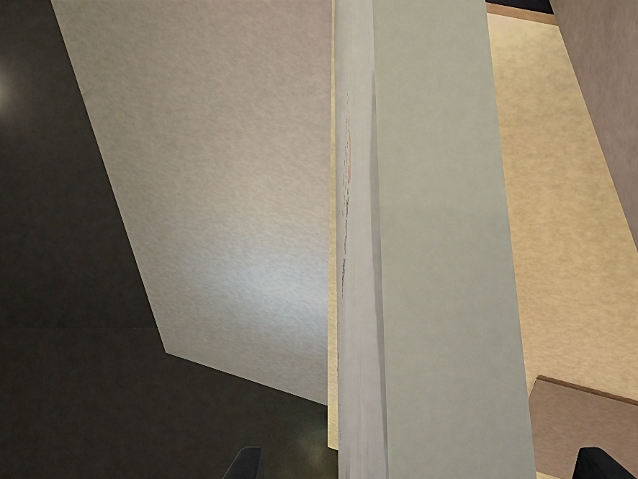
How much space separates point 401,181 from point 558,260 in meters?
0.980

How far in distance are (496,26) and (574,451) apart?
0.897m

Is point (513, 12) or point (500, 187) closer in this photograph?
point (500, 187)

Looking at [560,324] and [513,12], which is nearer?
[513,12]

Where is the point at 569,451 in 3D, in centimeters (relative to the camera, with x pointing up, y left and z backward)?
(-40.3, -47.6, -137.0)

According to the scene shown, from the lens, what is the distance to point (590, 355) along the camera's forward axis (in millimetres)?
1154

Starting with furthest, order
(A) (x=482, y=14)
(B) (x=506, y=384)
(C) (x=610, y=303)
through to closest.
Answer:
1. (C) (x=610, y=303)
2. (A) (x=482, y=14)
3. (B) (x=506, y=384)

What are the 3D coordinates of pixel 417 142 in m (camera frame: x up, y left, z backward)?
(0.014, -0.014, -0.106)

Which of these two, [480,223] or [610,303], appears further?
[610,303]

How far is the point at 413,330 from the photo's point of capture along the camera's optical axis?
0.095 m

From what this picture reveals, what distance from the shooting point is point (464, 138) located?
0.347ft

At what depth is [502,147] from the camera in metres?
0.915

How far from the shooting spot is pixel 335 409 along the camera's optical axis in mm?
1593

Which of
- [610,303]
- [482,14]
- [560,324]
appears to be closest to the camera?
[482,14]

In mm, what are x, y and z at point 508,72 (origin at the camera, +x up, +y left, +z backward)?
(192, -218, -833)

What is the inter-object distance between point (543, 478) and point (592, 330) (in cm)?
53.0

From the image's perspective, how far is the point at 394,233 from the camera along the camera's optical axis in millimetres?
100

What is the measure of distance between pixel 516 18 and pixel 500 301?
75.1 cm

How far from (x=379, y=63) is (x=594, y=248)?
3.117ft

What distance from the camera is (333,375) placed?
1485 millimetres

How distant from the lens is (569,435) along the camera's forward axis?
1.328m

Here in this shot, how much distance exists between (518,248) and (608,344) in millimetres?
237

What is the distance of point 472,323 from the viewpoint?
95 millimetres
